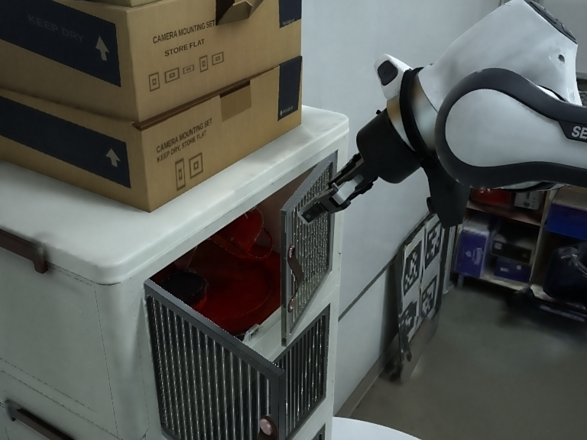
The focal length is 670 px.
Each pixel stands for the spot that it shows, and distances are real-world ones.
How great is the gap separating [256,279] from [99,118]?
0.465 meters

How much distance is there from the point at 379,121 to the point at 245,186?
166mm

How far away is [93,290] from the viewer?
62.2cm

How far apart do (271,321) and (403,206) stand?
154.7cm

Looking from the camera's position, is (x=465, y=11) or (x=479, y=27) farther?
(x=465, y=11)

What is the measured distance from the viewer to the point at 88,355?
678 mm

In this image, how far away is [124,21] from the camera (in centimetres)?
60.2

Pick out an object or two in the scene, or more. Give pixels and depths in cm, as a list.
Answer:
- brown cardboard box (66, 137): 71.1 cm

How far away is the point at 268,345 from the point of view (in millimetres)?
915

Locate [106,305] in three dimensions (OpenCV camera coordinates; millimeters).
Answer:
(-175, 80, 624)

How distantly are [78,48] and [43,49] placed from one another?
0.176ft

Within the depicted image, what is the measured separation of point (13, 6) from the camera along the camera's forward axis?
67.5 cm

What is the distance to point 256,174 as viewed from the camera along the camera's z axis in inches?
30.41

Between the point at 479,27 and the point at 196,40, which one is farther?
the point at 196,40

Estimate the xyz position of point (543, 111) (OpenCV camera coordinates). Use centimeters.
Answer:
(19.4, -8.5, 51.7)

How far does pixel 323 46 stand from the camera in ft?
5.179

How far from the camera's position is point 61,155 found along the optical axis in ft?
2.390

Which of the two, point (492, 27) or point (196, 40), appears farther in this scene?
point (196, 40)
